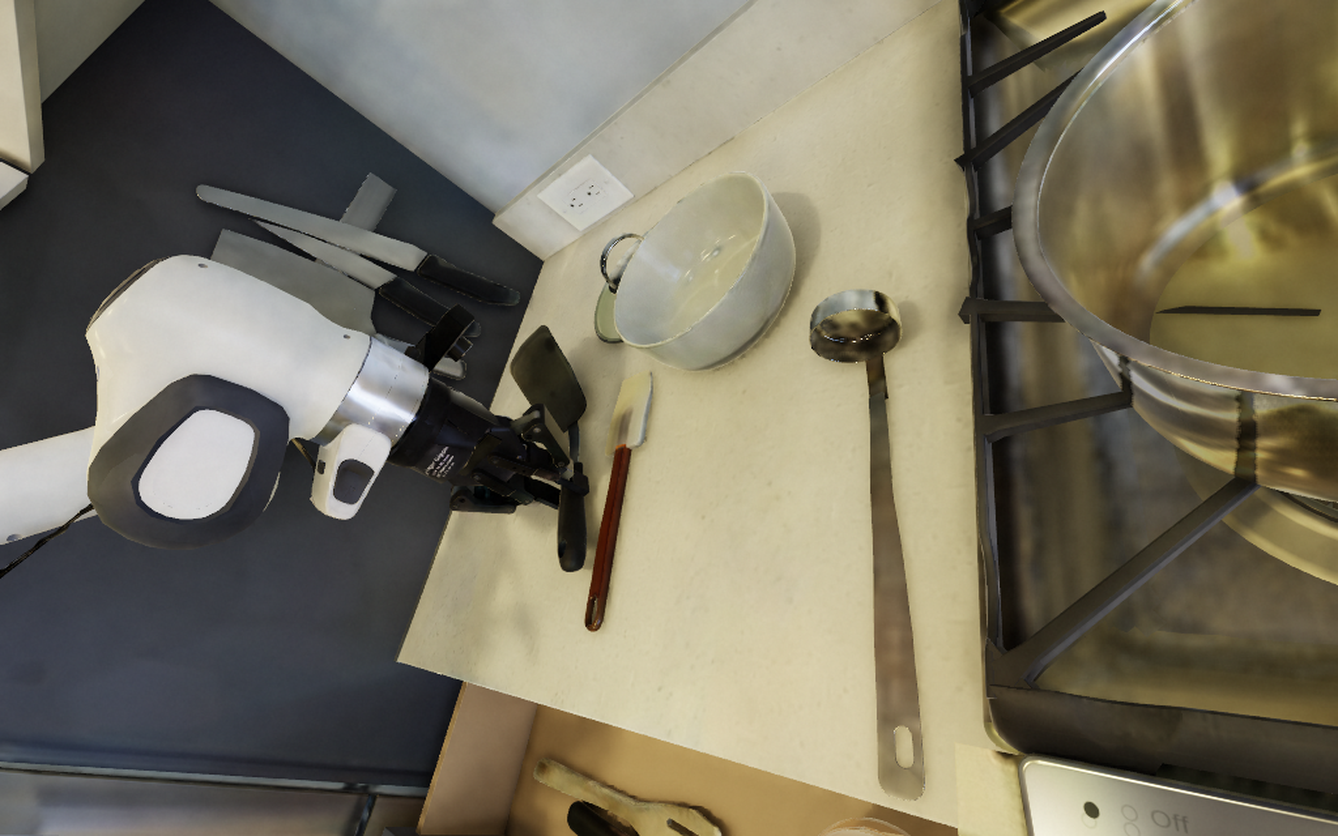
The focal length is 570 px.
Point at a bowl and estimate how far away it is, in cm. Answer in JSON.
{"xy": [682, 294], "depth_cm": 59.1}
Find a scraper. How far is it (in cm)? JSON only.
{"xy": [633, 426], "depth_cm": 54.8}
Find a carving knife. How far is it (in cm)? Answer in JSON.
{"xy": [363, 268], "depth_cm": 73.8}
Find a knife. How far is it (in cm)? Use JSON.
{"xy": [294, 220], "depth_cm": 69.0}
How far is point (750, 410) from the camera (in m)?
0.46
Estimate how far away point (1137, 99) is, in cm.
21.1
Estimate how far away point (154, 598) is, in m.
0.56
